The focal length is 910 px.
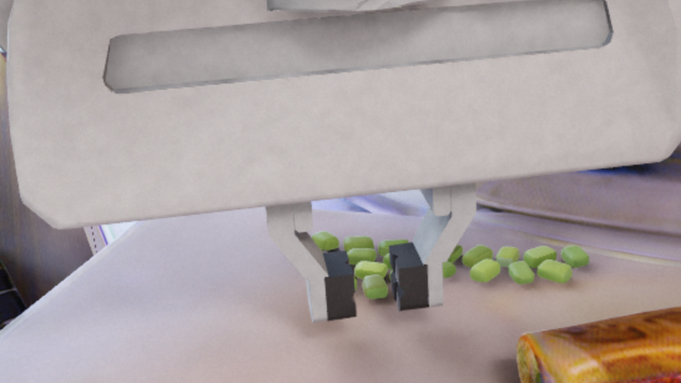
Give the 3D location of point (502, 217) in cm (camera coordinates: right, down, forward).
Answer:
(6.7, 1.1, 37.6)

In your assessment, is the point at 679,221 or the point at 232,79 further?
the point at 679,221

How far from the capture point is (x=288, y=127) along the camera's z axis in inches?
10.15

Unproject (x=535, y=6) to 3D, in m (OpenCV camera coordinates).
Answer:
(0.056, -0.053, 0.257)

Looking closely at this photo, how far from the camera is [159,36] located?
247 mm

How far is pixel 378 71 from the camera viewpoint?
0.26 m

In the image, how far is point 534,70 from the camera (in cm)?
26.1

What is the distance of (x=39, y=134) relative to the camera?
0.25 metres

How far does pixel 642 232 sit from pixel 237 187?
0.567ft

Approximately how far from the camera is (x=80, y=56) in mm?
243

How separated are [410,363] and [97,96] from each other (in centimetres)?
12.5

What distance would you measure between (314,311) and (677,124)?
0.13m

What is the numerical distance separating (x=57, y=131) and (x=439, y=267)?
0.403 ft

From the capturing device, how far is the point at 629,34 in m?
0.26

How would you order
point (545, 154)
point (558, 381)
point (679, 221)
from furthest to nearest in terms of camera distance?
point (679, 221) → point (545, 154) → point (558, 381)

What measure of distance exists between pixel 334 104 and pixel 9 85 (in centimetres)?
8.7

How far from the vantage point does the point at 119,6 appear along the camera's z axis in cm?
24.0

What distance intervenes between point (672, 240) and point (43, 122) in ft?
0.76

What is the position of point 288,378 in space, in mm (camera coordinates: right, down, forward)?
(-16, 58, 284)

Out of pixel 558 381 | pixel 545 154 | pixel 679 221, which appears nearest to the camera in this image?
pixel 558 381

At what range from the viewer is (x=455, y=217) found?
0.931 ft

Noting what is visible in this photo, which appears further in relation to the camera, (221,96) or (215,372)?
(215,372)
